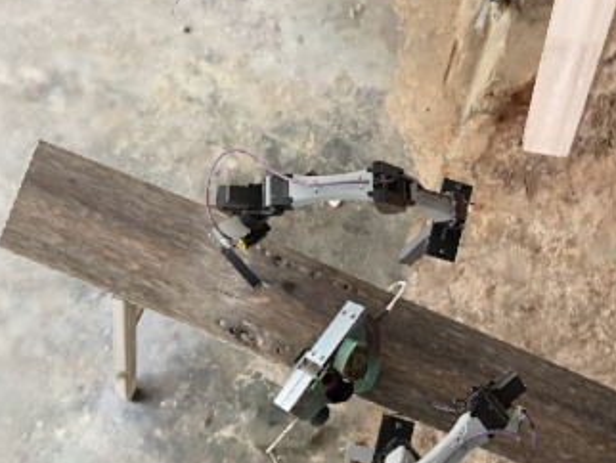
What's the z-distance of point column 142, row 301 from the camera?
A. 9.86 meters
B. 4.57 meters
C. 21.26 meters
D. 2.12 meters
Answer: D.
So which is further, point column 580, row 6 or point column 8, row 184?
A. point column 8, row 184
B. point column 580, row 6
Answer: A.
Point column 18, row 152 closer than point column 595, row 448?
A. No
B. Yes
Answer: A.
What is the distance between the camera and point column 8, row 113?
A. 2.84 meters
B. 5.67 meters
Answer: A.
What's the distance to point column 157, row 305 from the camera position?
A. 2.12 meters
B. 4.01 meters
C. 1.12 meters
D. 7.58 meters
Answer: A.
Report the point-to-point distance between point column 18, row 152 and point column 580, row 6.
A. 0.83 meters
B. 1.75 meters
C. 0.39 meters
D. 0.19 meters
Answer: B.
